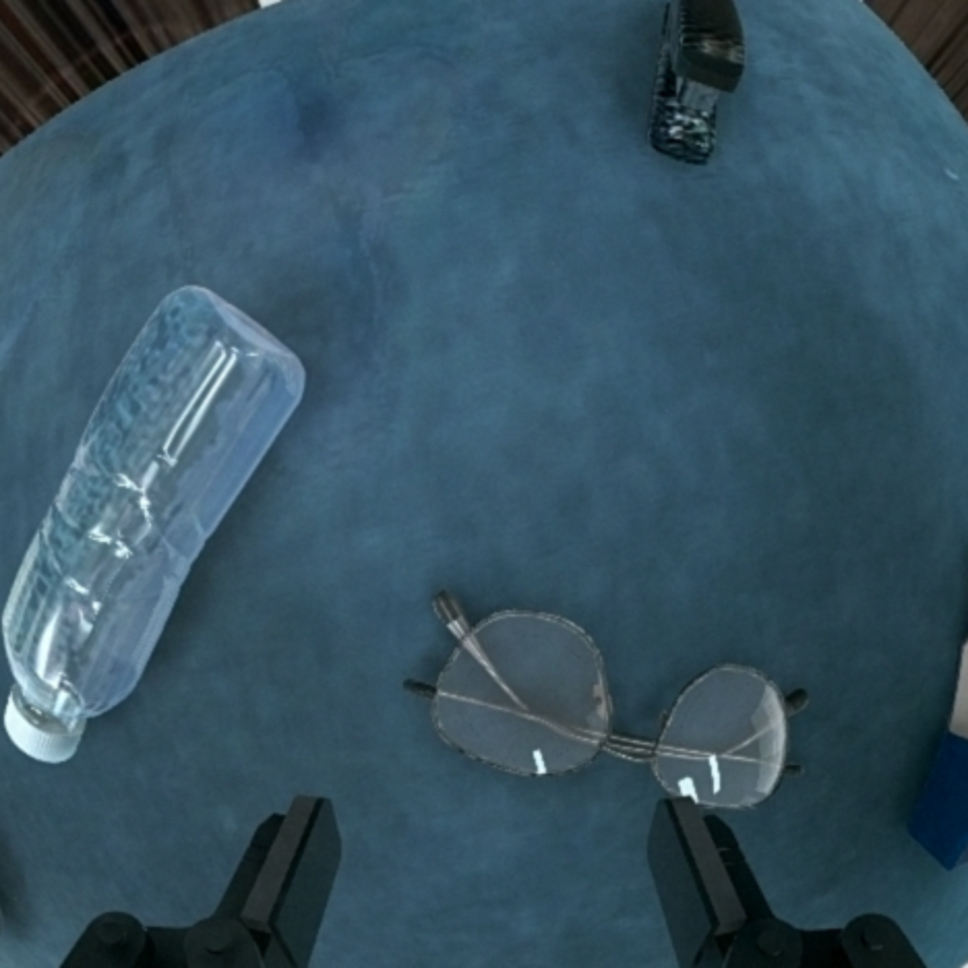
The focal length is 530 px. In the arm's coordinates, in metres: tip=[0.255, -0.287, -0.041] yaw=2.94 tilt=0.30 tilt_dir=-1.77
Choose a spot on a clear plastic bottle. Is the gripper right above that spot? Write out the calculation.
Clear plastic bottle: at (77, 576)
Going straight down, the gripper lands at: (494, 766)
Error right in the picture ~ -0.119 m
Error up in the picture ~ 0.051 m
Picture right, in the arm's axes = (cos(yaw), sin(yaw)) = (cos(2.94), sin(2.94)) = (-0.980, 0.200)
Picture up, in the arm's axes = (-sin(yaw), cos(yaw)) = (-0.200, -0.980)
Move = error right * picture right + error up * picture up = -0.119 * (-0.980, 0.200) + 0.051 * (-0.200, -0.980) = (0.106, -0.074) m
Target = tip + move = (0.255, -0.287) + (0.106, -0.074) = (0.361, -0.361) m
Distance to move = sqrt(0.106**2 + (-0.074)**2) = 0.129 m
Lined up (within 0.02 m)? 0.129 >= 0.02, so no
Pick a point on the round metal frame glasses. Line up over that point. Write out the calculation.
Round metal frame glasses: at (555, 702)
Going straight down, the gripper lands at: (494, 766)
Error right in the picture ~ 0.018 m
Error up in the picture ~ 0.019 m
Picture right, in the arm's axes = (cos(yaw), sin(yaw)) = (cos(2.94), sin(2.94)) = (-0.980, 0.200)
Picture up, in the arm's axes = (-sin(yaw), cos(yaw)) = (-0.200, -0.980)
Move = error right * picture right + error up * picture up = 0.018 * (-0.980, 0.200) + 0.019 * (-0.200, -0.980) = (-0.021, -0.015) m
Target = tip + move = (0.255, -0.287) + (-0.021, -0.015) = (0.234, -0.302) m
Distance to move = sqrt((-0.021)**2 + (-0.015)**2) = 0.026 m
Lined up before the move (within 0.02 m)? 0.026 >= 0.02, so no
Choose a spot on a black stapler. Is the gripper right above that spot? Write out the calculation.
Black stapler: at (689, 133)
Going straight down, the gripper lands at: (494, 766)
Error right in the picture ~ 0.081 m
Error up in the picture ~ 0.229 m
Picture right, in the arm's axes = (cos(yaw), sin(yaw)) = (cos(2.94), sin(2.94)) = (-0.980, 0.200)
Picture up, in the arm's axes = (-sin(yaw), cos(yaw)) = (-0.200, -0.980)
Move = error right * picture right + error up * picture up = 0.081 * (-0.980, 0.200) + 0.229 * (-0.200, -0.980) = (-0.125, -0.208) m
Target = tip + move = (0.255, -0.287) + (-0.125, -0.208) = (0.130, -0.495) m
Distance to move = sqrt((-0.125)**2 + (-0.208)**2) = 0.243 m
Lined up (within 0.02 m)? 0.243 >= 0.02, so no
